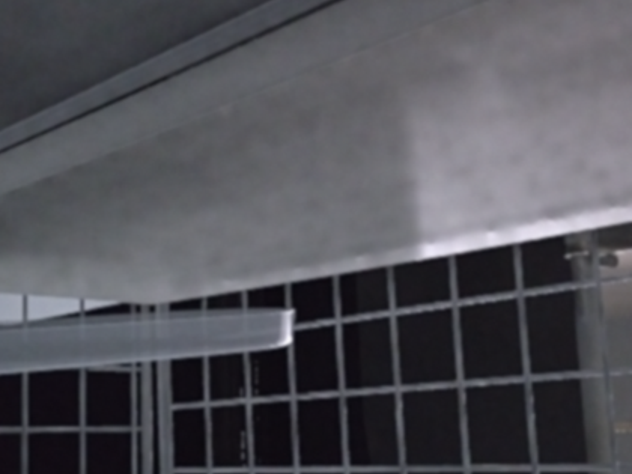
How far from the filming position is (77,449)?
4.634ft

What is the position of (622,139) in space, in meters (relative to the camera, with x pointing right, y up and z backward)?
(0.060, 0.019, -0.203)

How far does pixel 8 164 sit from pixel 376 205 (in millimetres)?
87

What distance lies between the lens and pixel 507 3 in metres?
0.14

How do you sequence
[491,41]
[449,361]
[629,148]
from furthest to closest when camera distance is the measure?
[449,361] → [629,148] → [491,41]

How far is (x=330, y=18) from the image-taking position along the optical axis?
0.16 m

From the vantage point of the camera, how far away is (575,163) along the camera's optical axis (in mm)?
220

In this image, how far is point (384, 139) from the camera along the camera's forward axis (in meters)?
0.20

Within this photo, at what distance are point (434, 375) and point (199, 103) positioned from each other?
1.90m

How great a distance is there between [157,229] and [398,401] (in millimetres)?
112

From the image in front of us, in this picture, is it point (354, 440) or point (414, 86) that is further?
point (354, 440)

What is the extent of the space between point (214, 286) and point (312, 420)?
1197 millimetres

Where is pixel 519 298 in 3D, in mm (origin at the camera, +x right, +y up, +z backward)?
(61, -19, -311)

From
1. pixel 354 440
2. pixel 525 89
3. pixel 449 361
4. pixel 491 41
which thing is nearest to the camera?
pixel 491 41

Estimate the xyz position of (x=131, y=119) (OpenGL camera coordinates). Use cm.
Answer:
(-3.5, 2.2, -19.5)

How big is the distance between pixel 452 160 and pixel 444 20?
0.07 m

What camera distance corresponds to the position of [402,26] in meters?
0.15

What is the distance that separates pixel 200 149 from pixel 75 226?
0.08 meters

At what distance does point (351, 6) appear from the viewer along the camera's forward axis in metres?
0.16

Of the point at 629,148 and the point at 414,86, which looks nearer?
the point at 414,86

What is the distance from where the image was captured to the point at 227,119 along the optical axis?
0.18 metres

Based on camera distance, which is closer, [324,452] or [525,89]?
[525,89]

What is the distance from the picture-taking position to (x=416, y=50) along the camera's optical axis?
15.3cm
